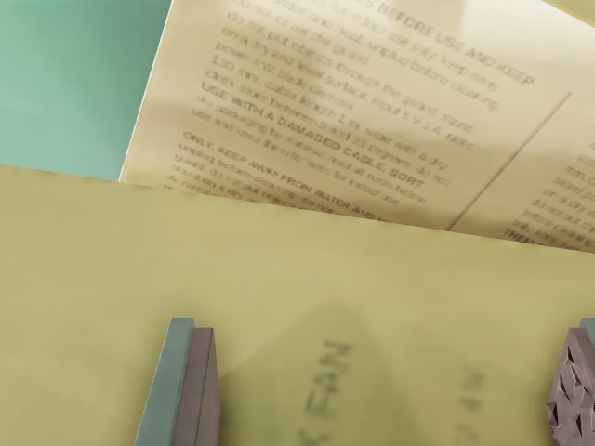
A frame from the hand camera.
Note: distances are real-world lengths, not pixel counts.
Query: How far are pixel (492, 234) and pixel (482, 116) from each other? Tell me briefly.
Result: Estimated: 1.5 inches.
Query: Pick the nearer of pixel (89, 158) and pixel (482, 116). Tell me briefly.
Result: pixel (482, 116)
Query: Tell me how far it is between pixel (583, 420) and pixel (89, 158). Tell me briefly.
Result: About 10.7 inches, straight-line.
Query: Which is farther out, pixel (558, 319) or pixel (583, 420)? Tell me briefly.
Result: Probably pixel (558, 319).
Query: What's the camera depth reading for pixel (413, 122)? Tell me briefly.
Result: I'd say 6.7 inches.
